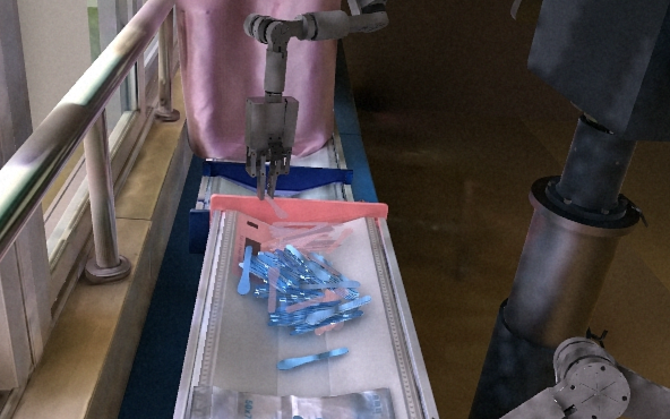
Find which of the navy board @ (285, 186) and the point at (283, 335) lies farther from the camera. the navy board @ (285, 186)
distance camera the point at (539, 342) 1.00 meters
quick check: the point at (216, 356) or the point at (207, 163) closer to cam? the point at (216, 356)
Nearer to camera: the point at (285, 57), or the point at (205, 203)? the point at (285, 57)
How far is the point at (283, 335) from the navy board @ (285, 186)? 0.59 meters
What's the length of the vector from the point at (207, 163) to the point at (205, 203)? 0.13 meters
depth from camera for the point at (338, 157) 1.77 meters
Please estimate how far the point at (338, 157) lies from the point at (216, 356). 0.89 meters
